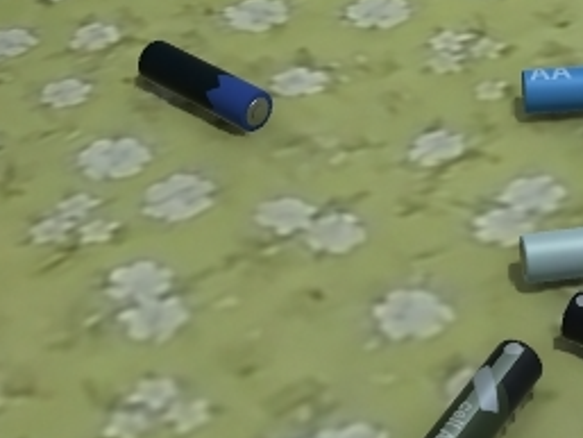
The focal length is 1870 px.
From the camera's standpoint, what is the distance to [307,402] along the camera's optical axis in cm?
49.1

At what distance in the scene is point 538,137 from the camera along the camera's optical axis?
22.72 inches

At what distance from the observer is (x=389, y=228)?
54.6cm

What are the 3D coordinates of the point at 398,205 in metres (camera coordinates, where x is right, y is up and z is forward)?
(0.032, 0.004, 0.555)

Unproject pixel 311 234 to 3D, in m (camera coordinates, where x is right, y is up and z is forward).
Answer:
(0.006, -0.005, 0.546)

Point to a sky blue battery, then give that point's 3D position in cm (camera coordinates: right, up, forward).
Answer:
[543, 91], at (7.8, 4.0, 57.7)

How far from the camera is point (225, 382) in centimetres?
49.9

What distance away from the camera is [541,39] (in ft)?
2.035

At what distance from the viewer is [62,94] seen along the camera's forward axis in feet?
2.024

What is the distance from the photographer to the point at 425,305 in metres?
0.518

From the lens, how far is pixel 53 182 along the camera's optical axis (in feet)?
1.900
